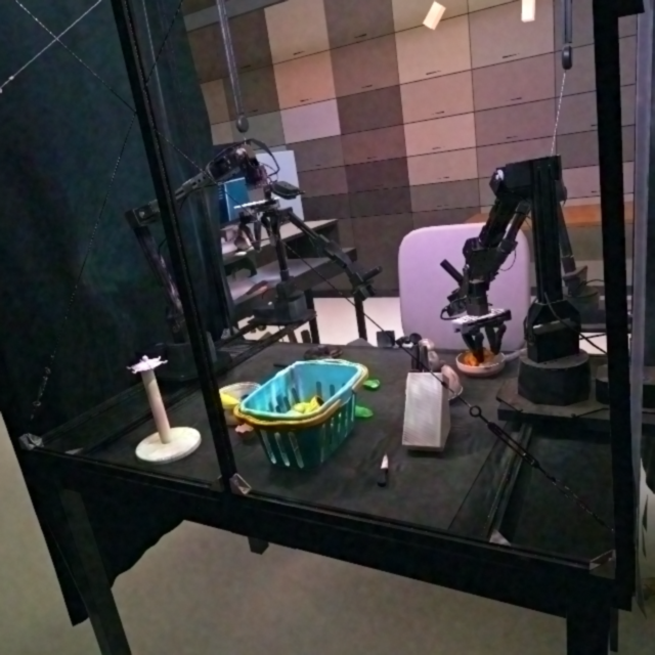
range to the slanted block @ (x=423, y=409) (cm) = 100.6
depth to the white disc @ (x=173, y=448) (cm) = 114.1
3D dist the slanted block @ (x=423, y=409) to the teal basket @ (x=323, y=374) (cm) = 24.8
